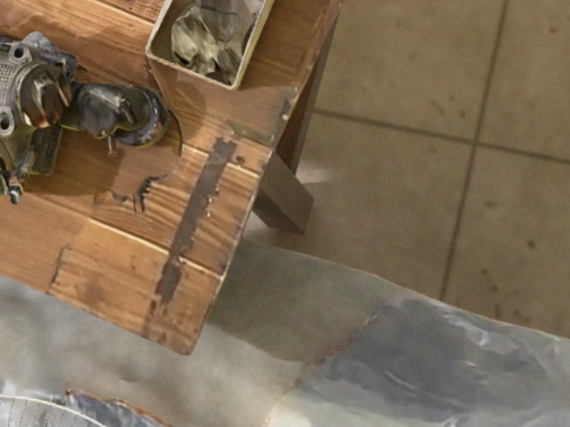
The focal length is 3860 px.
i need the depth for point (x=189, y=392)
371 cm.
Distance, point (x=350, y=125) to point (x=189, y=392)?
71 cm.
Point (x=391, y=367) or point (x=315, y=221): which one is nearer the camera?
Point (x=391, y=367).
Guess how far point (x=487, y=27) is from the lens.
434 cm.
